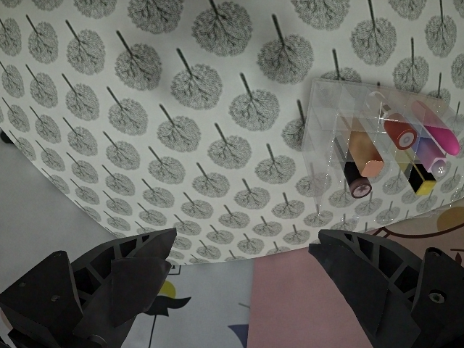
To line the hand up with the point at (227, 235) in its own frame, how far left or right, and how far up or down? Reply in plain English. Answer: To center the point at (227, 235) on the tool axis, the gripper moves 2.7 cm left and 13.3 cm down.
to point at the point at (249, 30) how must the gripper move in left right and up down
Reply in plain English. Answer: Centering the claw on the point at (249, 30) means moving it 0.4 cm right and 14.3 cm up.
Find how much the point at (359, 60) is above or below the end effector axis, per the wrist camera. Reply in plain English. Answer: Relative to where the jaws point in the wrist view, the point at (359, 60) is 12.7 cm up.
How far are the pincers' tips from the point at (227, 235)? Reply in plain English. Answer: The distance from the fingertips to the point at (227, 235) is 29.3 cm.
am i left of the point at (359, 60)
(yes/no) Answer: Yes.
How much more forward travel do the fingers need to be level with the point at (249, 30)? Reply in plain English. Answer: Counting only the direction the gripper points, the point at (249, 30) is ahead of the jaw tips by 8.4 cm.
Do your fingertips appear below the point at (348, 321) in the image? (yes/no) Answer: No.
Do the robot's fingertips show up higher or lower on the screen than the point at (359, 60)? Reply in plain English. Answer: The robot's fingertips are lower in the image.
